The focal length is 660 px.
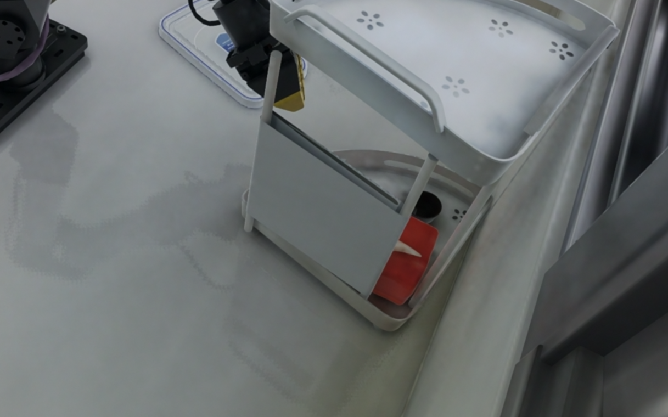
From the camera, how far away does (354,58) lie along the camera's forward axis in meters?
0.498

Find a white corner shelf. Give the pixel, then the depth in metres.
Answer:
(437, 46), 0.577 metres

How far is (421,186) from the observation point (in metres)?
0.536

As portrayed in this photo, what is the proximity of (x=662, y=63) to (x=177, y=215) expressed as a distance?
522 millimetres

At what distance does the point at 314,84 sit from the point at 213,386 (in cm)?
45.0

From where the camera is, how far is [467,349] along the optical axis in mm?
540

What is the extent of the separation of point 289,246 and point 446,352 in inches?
8.41

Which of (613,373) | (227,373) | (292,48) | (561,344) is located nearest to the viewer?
(613,373)

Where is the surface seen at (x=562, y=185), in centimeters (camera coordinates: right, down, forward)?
(17.2, -1.7, 50.3)

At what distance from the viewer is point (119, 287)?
2.331 feet

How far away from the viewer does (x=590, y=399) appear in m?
0.333

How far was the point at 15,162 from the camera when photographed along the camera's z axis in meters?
0.769

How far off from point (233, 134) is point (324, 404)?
364 millimetres

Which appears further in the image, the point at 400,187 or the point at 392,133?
the point at 392,133

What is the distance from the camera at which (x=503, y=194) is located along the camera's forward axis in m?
0.756

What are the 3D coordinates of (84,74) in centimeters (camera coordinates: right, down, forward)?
(-32.4, -17.5, 86.1)

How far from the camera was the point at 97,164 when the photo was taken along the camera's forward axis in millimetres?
790

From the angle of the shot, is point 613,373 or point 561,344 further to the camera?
point 561,344
